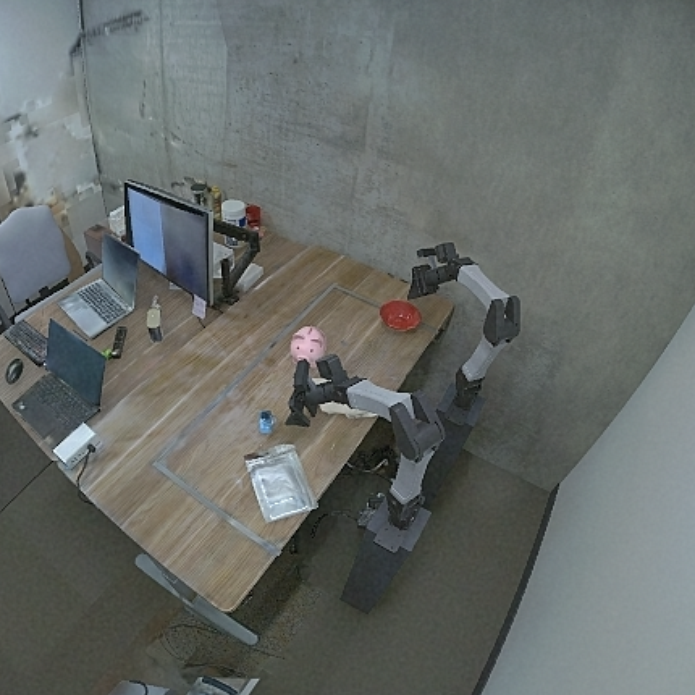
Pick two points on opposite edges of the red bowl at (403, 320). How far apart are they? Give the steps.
True size ≈ 16.4 cm
Edge pixels: (380, 315), (421, 315)
Apparent size = 421 − 380 = 41 px
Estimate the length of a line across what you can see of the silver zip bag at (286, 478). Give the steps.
True size ≈ 15.2 cm
Edge pixels: (255, 489), (305, 473)
Apparent size = √((305 − 255)² + (489 − 473)²) = 52 px
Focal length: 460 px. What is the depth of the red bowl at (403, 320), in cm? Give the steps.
Distance = focal length × true size ÷ apparent size = 460 × 16.4 ÷ 41 = 184.0 cm
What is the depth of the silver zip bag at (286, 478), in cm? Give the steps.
Distance = focal length × true size ÷ apparent size = 460 × 15.2 ÷ 52 = 134.5 cm
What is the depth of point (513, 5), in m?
1.129
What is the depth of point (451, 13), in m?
1.246
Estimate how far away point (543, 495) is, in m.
2.263
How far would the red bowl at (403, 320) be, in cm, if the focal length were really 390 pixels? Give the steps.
Distance = focal length × true size ÷ apparent size = 390 × 16.4 ÷ 41 = 156.0 cm
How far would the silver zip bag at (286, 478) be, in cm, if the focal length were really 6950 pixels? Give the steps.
Distance = focal length × true size ÷ apparent size = 6950 × 15.2 ÷ 52 = 2031.5 cm
